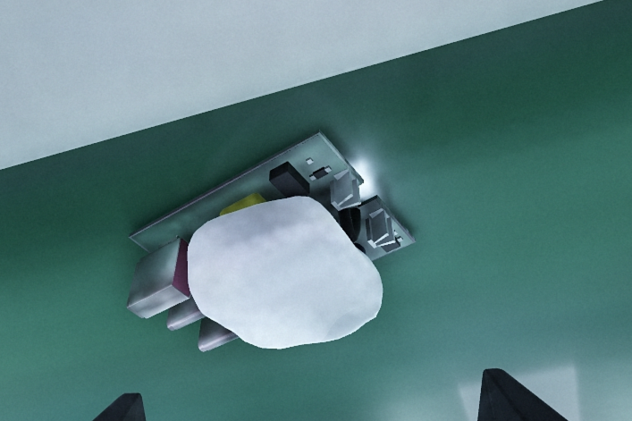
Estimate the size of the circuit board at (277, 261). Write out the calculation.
Real size ≈ 5.4 cm
Edge pixels: (166, 324), (384, 203)
Apparent size = √((384 − 166)² + (324 − 203)²) = 249 px
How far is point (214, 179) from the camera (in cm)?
12.9
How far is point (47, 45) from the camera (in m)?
0.102
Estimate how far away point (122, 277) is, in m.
0.149
